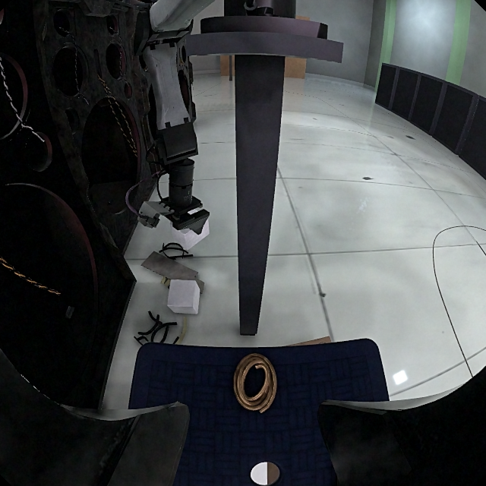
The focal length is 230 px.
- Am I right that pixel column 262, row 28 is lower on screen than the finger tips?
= no
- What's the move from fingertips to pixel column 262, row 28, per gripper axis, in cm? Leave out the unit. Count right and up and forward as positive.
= [+0.5, +18.3, +1.8]
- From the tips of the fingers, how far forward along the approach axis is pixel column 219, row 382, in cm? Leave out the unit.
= 8.2
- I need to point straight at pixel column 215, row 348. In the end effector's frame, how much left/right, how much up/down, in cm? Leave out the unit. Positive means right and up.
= [-3.1, -4.0]
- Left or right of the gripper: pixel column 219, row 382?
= left
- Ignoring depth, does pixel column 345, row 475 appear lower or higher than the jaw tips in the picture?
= lower
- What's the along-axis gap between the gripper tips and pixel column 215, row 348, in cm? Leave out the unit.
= 10.9
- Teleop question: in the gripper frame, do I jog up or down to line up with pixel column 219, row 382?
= down
